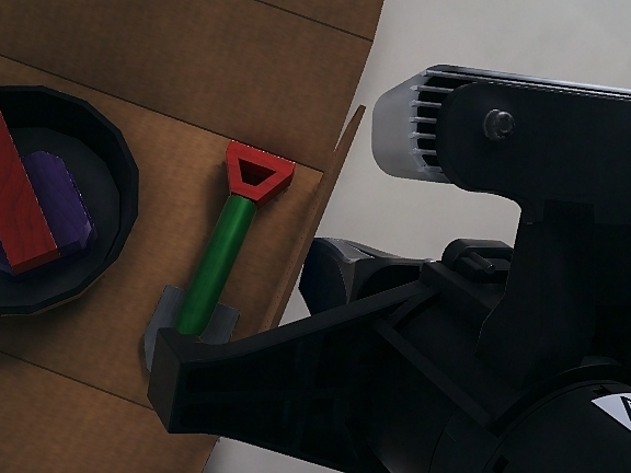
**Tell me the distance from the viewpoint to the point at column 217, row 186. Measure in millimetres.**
Approximately 438 mm.

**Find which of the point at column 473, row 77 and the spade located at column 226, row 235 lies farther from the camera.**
The spade located at column 226, row 235 is deeper.

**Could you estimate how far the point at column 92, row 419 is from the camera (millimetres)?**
About 390 mm.

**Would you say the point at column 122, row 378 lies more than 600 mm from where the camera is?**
no

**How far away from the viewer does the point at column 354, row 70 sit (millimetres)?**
That's 441 mm.

